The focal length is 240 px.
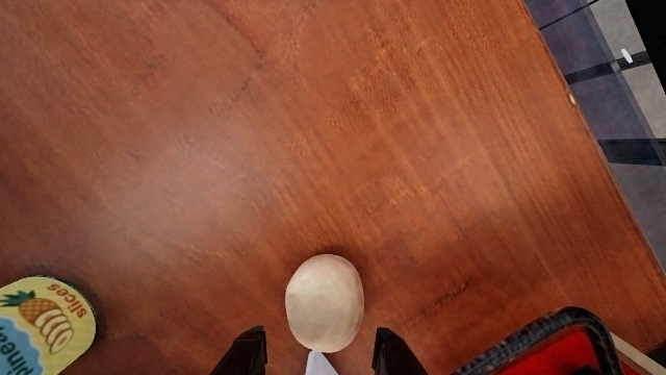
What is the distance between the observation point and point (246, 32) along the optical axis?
0.13 m

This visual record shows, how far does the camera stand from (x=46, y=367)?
0.437 ft

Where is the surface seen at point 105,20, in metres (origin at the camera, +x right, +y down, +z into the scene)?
(-0.124, -0.091, 0.130)

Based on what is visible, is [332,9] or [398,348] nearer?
[398,348]

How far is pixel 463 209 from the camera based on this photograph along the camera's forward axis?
0.15m

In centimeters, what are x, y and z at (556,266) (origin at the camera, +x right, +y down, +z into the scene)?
(14.2, 5.0, 15.2)

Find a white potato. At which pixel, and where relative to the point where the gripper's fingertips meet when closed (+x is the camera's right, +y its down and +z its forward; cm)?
(316, 324), offset (-0.3, -0.2, 0.8)

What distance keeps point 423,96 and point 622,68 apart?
1.954ft

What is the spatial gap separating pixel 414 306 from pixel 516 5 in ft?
0.60

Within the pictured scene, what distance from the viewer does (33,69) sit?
135mm

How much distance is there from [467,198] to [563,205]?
58 millimetres

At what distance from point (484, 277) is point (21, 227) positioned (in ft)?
0.98

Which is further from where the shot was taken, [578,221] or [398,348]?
[578,221]

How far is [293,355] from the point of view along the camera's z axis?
0.17 m

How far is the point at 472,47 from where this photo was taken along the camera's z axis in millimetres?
130

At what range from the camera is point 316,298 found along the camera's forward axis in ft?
0.40

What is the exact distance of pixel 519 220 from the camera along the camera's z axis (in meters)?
0.15

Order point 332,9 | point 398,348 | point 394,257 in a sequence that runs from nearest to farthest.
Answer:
point 398,348 < point 332,9 < point 394,257
